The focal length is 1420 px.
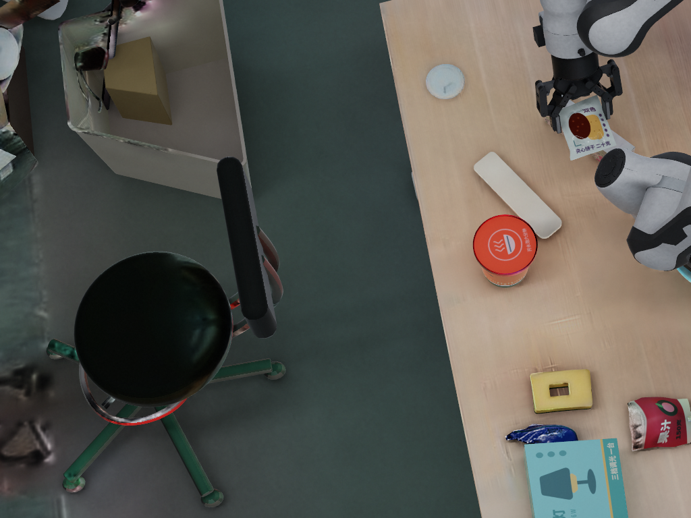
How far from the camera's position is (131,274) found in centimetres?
278.8

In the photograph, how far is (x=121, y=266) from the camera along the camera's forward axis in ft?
9.17

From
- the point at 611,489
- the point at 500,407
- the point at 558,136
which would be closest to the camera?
the point at 611,489

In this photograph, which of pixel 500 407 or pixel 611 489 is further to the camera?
pixel 500 407

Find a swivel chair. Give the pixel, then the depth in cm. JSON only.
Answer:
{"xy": [179, 309], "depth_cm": 275.2}

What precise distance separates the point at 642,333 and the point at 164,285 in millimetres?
920

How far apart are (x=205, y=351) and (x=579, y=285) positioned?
2.367 ft

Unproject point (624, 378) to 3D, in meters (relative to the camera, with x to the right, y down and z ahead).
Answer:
(0.481, 0.207, 2.454)

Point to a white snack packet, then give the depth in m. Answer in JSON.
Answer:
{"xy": [583, 139], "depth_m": 2.389}

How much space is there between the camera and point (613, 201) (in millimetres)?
2279

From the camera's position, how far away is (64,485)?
316.4cm

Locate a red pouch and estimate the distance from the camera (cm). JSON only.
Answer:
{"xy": [657, 430], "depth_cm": 239.4}

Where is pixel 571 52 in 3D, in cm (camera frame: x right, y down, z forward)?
(36.0, -32.9, 226.4)

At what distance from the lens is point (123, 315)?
2.76 m

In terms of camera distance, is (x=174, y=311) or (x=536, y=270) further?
(x=174, y=311)

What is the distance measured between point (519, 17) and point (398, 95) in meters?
0.28

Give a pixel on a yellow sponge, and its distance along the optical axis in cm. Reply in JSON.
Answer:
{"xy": [577, 386], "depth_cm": 242.9}

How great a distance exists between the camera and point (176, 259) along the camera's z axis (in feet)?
9.16

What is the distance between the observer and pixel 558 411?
2.44 meters

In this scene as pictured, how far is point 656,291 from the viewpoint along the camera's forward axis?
2502 millimetres

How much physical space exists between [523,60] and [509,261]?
0.46 meters
